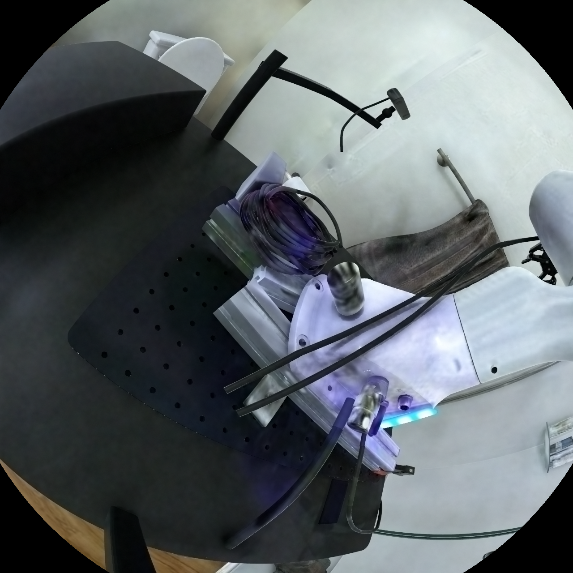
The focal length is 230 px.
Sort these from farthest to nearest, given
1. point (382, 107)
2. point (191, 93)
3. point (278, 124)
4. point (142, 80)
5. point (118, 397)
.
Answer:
point (278, 124) > point (382, 107) > point (191, 93) > point (142, 80) > point (118, 397)

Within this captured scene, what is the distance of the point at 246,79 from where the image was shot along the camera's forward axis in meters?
1.01

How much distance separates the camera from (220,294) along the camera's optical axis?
24.7 cm

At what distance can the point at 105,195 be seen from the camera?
204 millimetres

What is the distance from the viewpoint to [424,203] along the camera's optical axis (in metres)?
0.78

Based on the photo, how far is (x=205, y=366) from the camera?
0.20 meters

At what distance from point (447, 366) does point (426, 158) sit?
0.89m

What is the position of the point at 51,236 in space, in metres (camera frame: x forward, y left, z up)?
(0.145, 0.240, 0.051)

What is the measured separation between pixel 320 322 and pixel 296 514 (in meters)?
0.24

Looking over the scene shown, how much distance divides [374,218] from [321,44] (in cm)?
97.6

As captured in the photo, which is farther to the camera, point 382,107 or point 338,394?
point 382,107

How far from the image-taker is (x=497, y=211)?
0.60 metres

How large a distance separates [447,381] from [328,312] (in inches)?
5.75

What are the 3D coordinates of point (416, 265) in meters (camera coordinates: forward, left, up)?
(0.795, -0.502, 0.082)

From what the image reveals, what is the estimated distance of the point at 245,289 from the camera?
0.22 metres

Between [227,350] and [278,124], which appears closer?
[227,350]

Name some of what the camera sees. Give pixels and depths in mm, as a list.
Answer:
- coiled cable (262, 226): 226 mm
- loose cord (269, 514): 132 mm

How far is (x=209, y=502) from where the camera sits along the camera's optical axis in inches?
5.61
